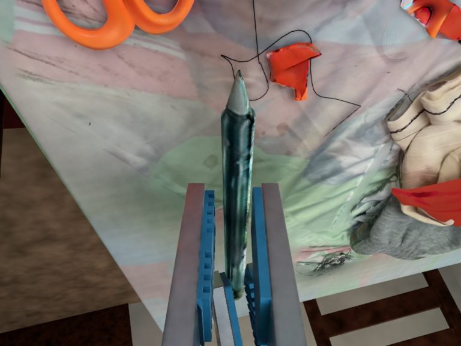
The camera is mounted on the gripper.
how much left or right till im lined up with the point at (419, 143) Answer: right by 5.7 inches
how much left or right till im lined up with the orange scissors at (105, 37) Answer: left by 2.3 inches
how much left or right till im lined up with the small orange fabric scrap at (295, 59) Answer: right by 1.4 inches
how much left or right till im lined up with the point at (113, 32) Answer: left by 2.1 inches
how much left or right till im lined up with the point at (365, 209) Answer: right by 5.2 inches
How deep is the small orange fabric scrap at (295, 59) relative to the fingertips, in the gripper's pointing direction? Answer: 4.5 inches
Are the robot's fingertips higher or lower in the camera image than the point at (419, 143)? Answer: lower
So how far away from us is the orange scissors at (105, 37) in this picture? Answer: 8.0 inches
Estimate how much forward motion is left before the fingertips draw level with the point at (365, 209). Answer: 8.2 inches
